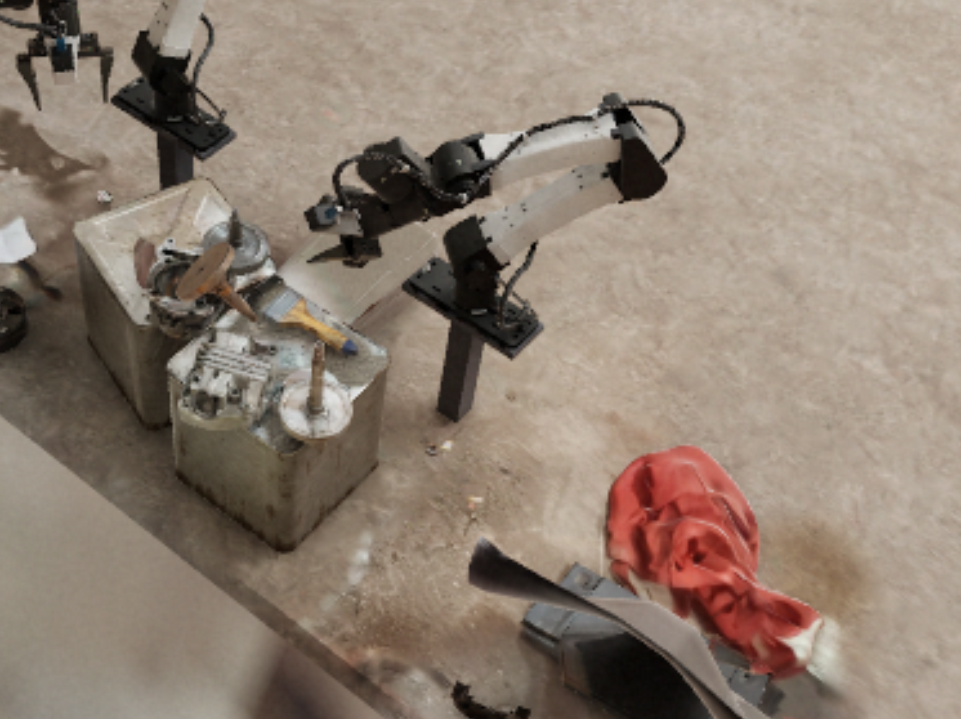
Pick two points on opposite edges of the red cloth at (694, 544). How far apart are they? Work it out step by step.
Actual span ≈ 37.5 cm
Edges: (613, 483), (814, 633)
Span in pixels = √((814 − 613)² + (633 − 483)²) = 251 px
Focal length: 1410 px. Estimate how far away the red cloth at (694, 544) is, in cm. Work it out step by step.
Distance = focal length × actual span ÷ span in pixels = 1410 × 37.5 ÷ 251 = 210.7 cm
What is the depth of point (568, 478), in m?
2.248
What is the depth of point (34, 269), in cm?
244.8
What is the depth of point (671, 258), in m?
2.559
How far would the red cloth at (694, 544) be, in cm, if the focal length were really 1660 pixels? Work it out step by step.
Distance = focal length × actual span ÷ span in pixels = 1660 × 37.5 ÷ 251 = 248.0 cm
